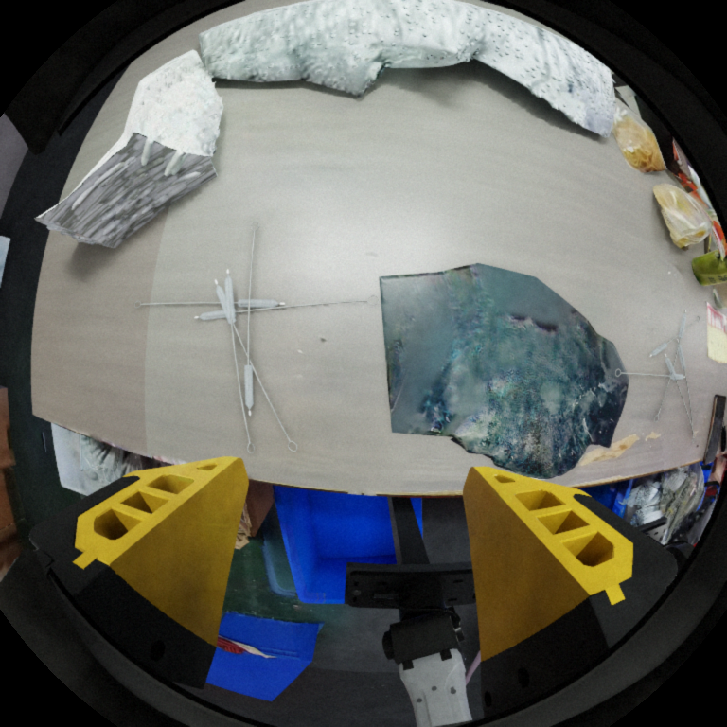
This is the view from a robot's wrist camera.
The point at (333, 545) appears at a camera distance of 104 centimetres.
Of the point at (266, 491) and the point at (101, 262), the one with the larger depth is the point at (266, 491).
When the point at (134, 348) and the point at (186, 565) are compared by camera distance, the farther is the point at (134, 348).
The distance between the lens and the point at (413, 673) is 18 centimetres.
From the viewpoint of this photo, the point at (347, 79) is 33 centimetres away.
